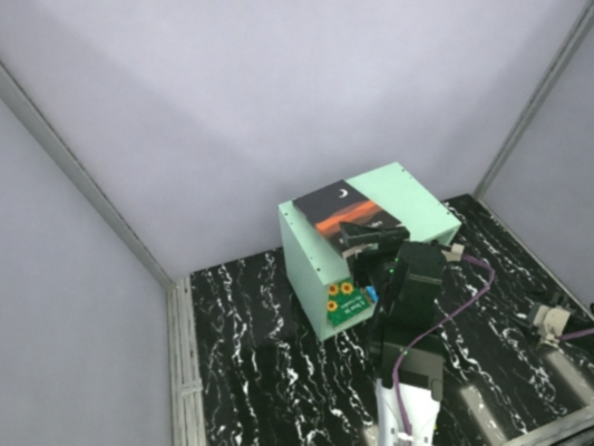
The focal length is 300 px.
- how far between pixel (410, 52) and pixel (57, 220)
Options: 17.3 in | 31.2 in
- 31.2 in
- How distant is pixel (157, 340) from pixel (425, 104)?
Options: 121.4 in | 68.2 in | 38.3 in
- 38.3 in
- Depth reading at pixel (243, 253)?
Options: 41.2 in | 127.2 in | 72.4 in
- 41.2 in
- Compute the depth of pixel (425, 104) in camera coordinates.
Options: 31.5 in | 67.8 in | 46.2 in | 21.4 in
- 31.5 in
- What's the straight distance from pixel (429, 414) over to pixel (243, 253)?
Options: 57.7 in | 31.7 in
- 31.7 in
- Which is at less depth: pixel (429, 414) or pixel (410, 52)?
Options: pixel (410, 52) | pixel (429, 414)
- pixel (429, 414)
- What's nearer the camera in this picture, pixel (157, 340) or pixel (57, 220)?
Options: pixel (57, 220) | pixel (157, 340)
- pixel (57, 220)
